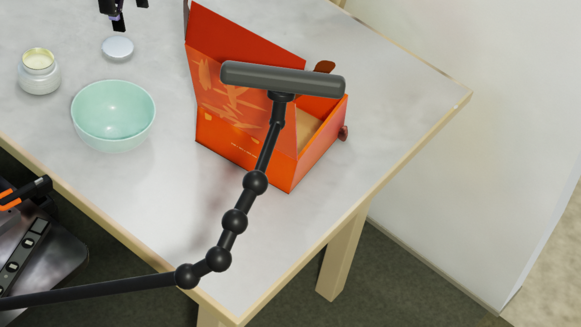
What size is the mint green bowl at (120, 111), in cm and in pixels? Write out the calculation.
Physical size ≈ 14.8 cm
Edge pixels: (71, 116), (155, 116)
Apparent size = 155 - 71 = 84 px
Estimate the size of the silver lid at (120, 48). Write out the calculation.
Physical size ≈ 6.3 cm
Edge pixels: (101, 48), (133, 48)
Apparent size = 133 - 101 = 32 px
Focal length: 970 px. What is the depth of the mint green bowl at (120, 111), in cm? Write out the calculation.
Depth = focal length × physical size / apparent size = 970 × 14.8 / 84 = 170.9 cm
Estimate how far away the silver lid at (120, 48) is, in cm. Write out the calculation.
Depth = focal length × physical size / apparent size = 970 × 6.3 / 32 = 191.0 cm
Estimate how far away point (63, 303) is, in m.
2.42
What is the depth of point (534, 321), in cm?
257.3
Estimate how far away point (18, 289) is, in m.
1.60
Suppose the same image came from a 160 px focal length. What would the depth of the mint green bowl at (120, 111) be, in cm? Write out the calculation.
Depth = focal length × physical size / apparent size = 160 × 14.8 / 84 = 28.2 cm
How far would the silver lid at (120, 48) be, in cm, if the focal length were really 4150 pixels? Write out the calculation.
Depth = focal length × physical size / apparent size = 4150 × 6.3 / 32 = 817.0 cm
